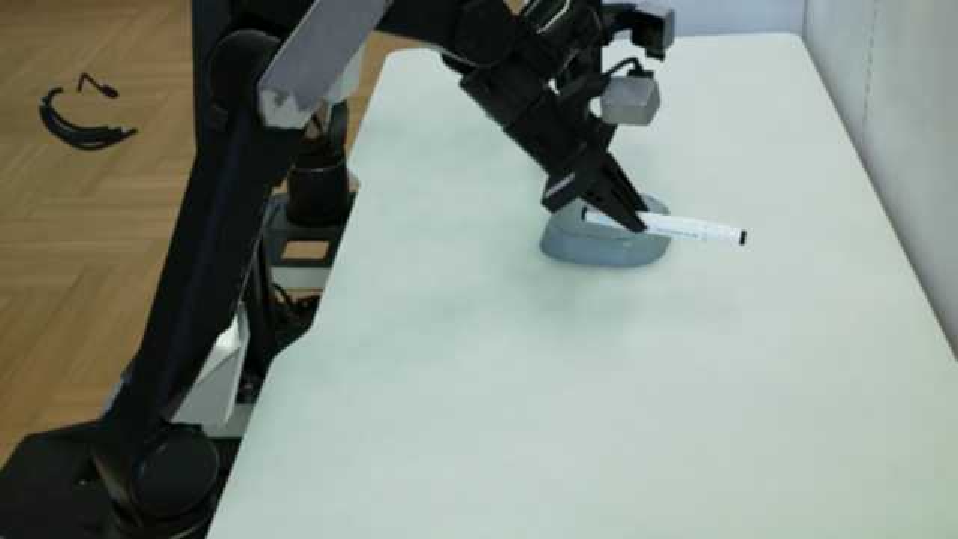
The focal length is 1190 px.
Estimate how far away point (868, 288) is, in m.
1.110
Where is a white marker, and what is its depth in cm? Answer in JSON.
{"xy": [680, 228], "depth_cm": 106.7}
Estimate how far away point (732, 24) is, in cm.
171.3
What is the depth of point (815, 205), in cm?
125.5
